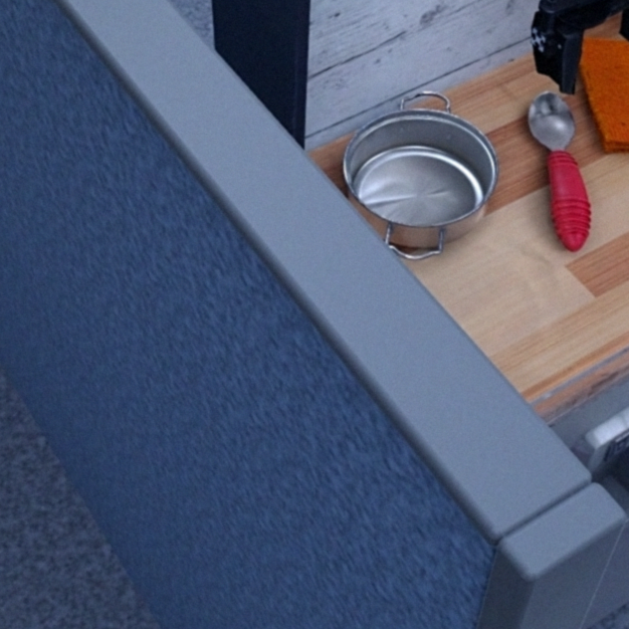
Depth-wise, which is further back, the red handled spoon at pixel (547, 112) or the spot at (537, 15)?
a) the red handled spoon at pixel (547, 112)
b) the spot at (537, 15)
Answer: a
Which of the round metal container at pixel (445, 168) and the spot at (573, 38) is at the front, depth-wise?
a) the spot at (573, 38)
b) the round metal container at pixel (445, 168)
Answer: a
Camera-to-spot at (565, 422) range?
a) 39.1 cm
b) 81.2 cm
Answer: b
